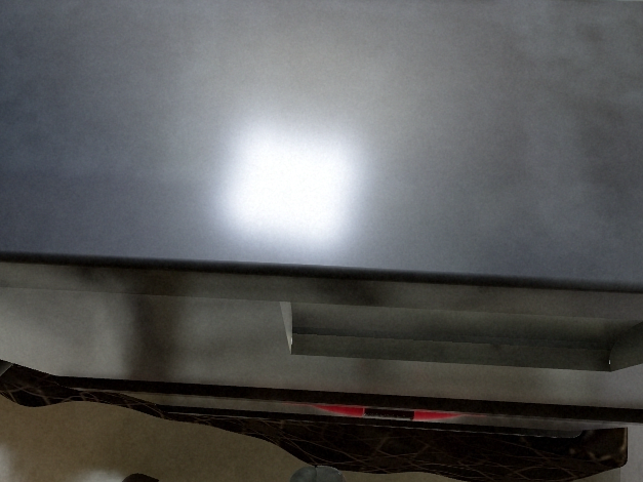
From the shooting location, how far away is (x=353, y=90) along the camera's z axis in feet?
0.262

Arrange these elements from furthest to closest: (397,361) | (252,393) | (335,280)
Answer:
(252,393) > (397,361) > (335,280)

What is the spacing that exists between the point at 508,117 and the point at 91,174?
0.058 meters

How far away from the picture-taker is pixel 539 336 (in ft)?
0.473

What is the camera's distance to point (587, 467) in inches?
16.70

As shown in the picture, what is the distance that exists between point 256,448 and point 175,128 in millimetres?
787

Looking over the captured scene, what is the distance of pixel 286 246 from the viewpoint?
0.234 ft

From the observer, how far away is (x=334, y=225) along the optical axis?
0.072 meters

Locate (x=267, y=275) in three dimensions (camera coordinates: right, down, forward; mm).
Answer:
(-7, 4, 71)

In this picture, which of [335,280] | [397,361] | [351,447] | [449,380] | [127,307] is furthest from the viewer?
[351,447]

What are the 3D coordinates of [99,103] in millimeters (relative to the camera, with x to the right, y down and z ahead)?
(-32, -20, 79)

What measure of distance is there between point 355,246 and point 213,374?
0.141 metres

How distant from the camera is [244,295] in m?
0.081

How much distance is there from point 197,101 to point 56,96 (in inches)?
0.81

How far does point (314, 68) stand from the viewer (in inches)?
3.20

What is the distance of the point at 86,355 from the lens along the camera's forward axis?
168 millimetres

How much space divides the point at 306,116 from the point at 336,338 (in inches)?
3.21

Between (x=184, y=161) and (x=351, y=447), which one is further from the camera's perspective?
(x=351, y=447)

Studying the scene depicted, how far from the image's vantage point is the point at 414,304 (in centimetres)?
8.0

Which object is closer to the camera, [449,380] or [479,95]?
[479,95]

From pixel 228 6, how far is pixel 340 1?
17 millimetres

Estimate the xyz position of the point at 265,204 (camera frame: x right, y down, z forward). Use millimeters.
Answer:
(-7, -5, 73)

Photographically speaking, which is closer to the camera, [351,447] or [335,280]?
[335,280]
